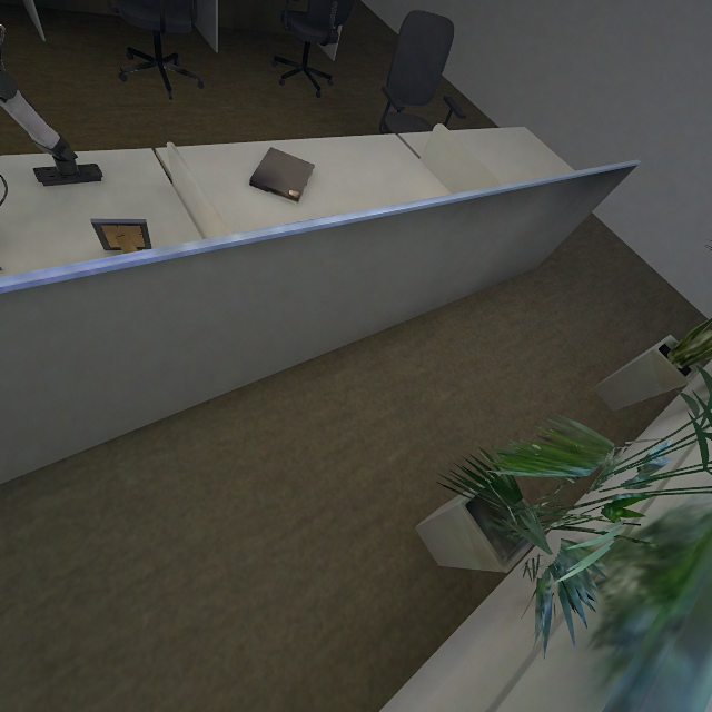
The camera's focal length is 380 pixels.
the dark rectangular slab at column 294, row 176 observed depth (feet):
6
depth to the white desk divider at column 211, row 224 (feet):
4
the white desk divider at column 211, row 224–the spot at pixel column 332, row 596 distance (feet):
5
